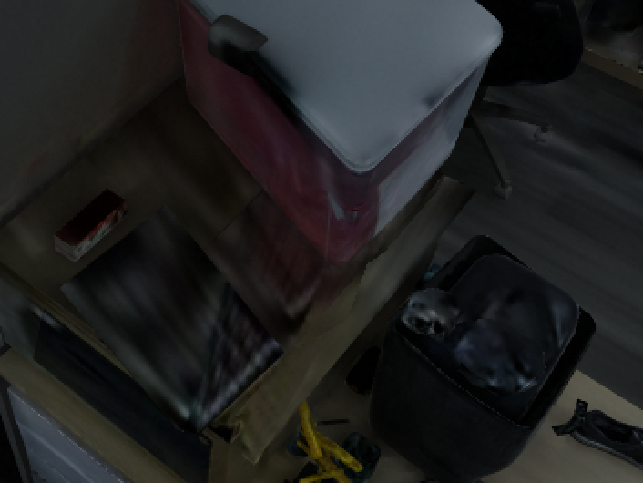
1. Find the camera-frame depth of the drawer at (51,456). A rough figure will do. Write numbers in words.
two hundred six centimetres
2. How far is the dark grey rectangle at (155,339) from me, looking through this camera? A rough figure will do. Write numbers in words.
one hundred sixty-two centimetres
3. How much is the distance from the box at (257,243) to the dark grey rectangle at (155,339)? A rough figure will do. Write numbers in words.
twenty-nine centimetres
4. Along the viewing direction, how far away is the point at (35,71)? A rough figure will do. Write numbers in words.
one hundred sixty-five centimetres
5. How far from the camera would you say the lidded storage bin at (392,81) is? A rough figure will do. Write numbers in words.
one hundred sixty-six centimetres
